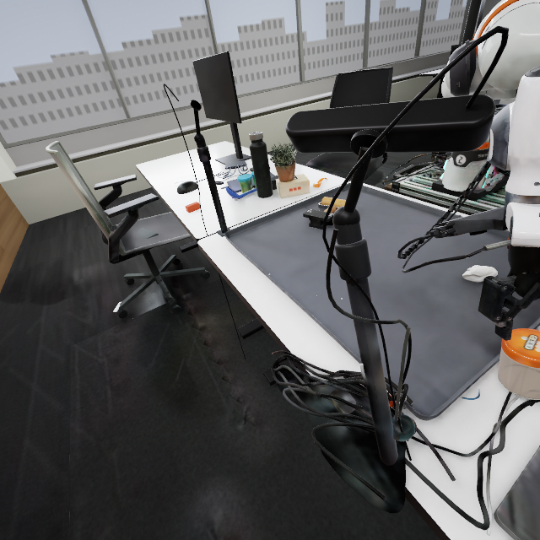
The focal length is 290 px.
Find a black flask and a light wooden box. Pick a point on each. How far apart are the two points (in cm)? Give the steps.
Black flask: pixel (256, 159), depth ≈ 119.8 cm
Light wooden box: pixel (299, 188), depth ≈ 125.4 cm
Difference in the image plane ≈ 21.2 cm
Depth difference = 125.4 - 119.8 = 5.6 cm
Straight-line distance = sqrt(difference in the image plane^2 + depth difference^2) = sqrt(21.2^2 + 5.6^2) = 21.9 cm
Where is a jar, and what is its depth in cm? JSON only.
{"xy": [519, 380], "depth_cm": 44.0}
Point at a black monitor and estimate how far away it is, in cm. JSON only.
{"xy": [225, 107], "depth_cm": 165.9}
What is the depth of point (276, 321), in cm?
66.6
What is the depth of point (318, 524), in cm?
94.2
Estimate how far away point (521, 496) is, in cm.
35.6
